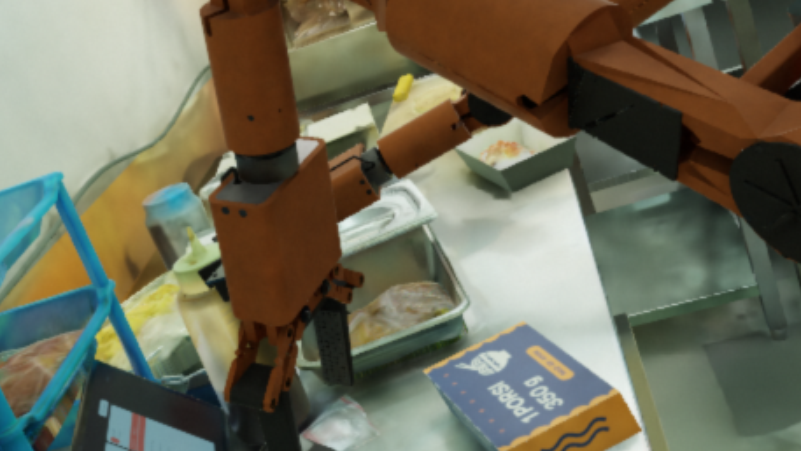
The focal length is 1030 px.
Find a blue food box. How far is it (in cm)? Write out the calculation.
Pixel: (568, 418)
Opposite edges: (471, 434), (589, 370)
Span in the image = sqrt((589 - 471)^2 + (434 - 370)^2) = 134 px
Real span ≈ 11.8 cm
Depth = focal length * real span / span in the image = 1030 * 11.8 / 134 = 90.7 cm
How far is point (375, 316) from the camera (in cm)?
115.8
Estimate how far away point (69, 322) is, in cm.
115.3
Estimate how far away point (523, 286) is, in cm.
117.1
